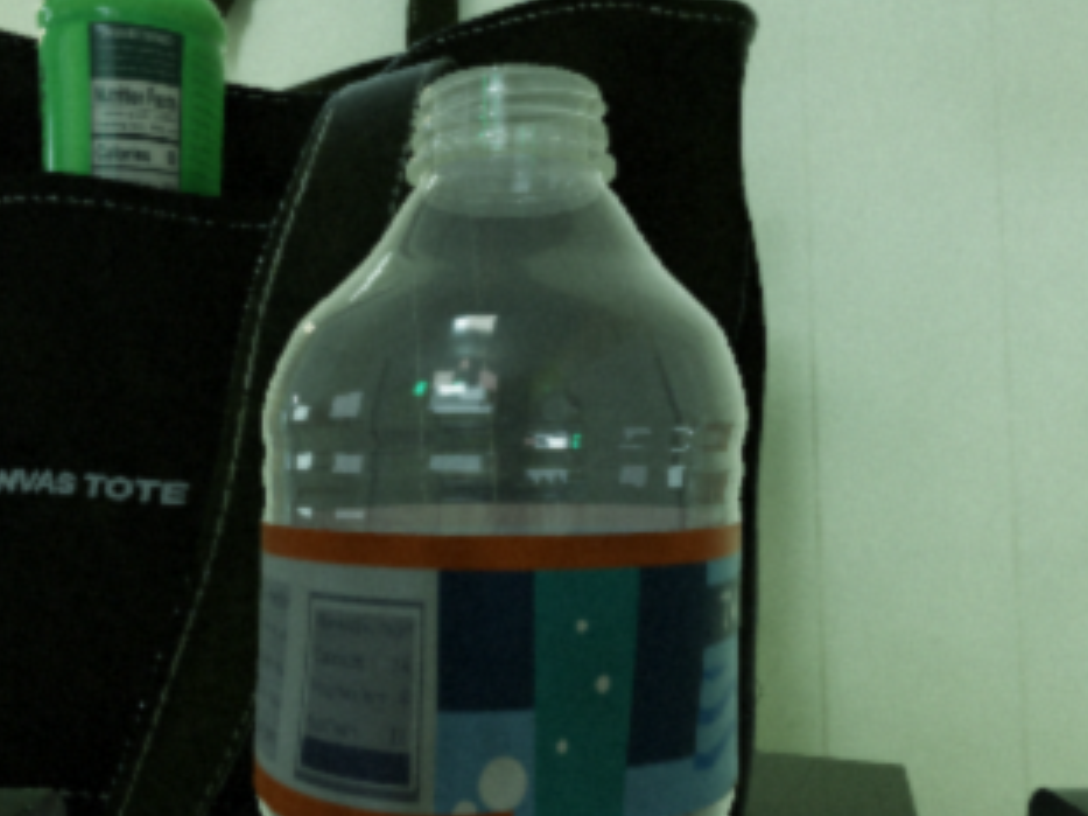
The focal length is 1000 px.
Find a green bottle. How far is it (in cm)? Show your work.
Location: (117, 57)
Opposite edges: (39, 28), (223, 28)
Apparent size = 223 − 39 = 184 px
Physical size ≈ 6.1 cm
Distance = focal length × physical size / apparent size = 1000 × 6.1 / 184 = 33.2 cm
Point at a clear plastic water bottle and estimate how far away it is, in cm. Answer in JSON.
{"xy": [557, 369], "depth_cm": 11.0}
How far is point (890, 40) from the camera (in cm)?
49.1
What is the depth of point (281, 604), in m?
0.121
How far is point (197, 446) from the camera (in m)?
0.312
